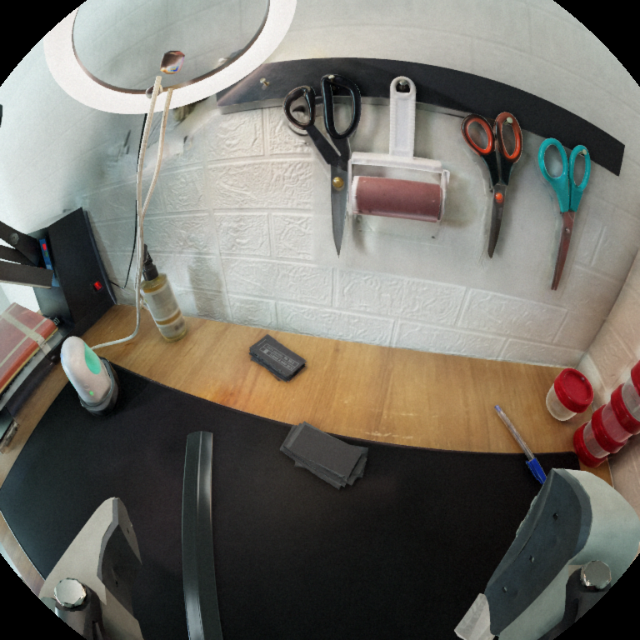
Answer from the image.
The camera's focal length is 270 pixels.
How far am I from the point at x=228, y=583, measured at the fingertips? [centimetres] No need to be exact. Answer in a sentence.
The point at x=228, y=583 is located 25 cm from the end effector's fingertips.
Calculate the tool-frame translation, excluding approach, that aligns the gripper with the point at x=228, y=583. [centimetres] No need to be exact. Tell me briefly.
Move 10 cm left and 22 cm down.
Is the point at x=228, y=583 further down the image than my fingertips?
Yes.
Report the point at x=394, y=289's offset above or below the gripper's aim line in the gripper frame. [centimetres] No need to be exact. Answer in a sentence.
In the gripper's frame, the point at x=394, y=289 sits relative to its pointing line, up or down, at 8 cm up.
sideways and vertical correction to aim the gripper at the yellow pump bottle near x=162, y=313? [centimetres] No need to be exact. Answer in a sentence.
The alignment correction needed for the yellow pump bottle near x=162, y=313 in the gripper's frame is 28 cm left and 5 cm up.
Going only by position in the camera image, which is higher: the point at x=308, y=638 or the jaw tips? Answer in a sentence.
The jaw tips are higher in the camera image.
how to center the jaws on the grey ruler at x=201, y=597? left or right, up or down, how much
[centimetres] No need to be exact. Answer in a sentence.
For the TCP to aim directly at the grey ruler, the required in-plane correction is 12 cm left and 23 cm down.
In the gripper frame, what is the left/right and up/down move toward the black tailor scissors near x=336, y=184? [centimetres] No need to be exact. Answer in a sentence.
The in-plane displacement between the gripper axis and the black tailor scissors near x=336, y=184 amounts to 2 cm right and 20 cm up.
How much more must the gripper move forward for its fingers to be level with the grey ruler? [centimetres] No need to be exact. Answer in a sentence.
The remaining forward travel before the fingers are even with the grey ruler is 6 cm.
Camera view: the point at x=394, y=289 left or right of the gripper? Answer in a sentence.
The lateral correction needed for the point at x=394, y=289 is to the right.
